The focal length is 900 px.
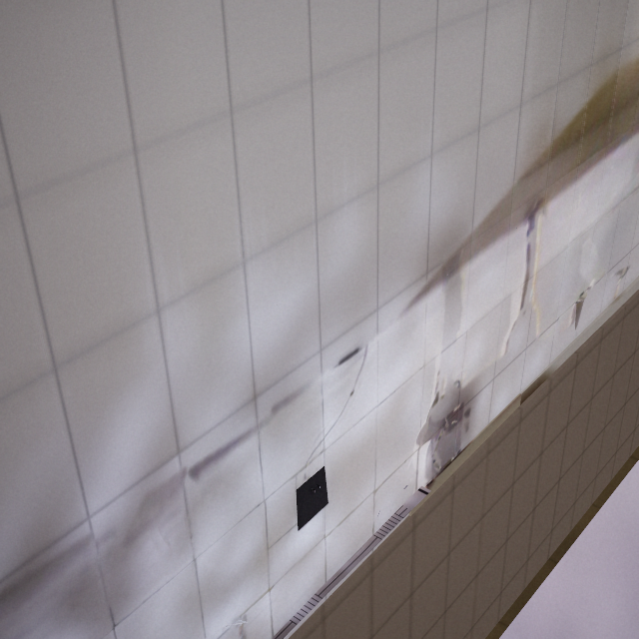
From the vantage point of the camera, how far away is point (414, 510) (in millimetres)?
1870

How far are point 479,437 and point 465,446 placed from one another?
0.055 meters

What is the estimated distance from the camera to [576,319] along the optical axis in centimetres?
229.8

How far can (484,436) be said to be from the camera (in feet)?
6.724

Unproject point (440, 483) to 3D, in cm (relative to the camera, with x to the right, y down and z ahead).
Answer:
(26.0, 35.2, 193.3)

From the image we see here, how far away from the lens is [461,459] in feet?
6.510

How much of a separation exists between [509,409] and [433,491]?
1.073ft

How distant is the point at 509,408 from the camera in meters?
2.119

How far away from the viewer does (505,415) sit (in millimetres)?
2113

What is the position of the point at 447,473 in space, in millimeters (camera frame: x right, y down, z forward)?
(277, 333, 1947)

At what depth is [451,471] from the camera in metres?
1.961

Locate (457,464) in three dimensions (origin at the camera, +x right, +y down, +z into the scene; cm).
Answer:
(30.3, 31.8, 197.5)

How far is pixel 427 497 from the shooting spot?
6.240ft

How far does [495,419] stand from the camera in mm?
2072
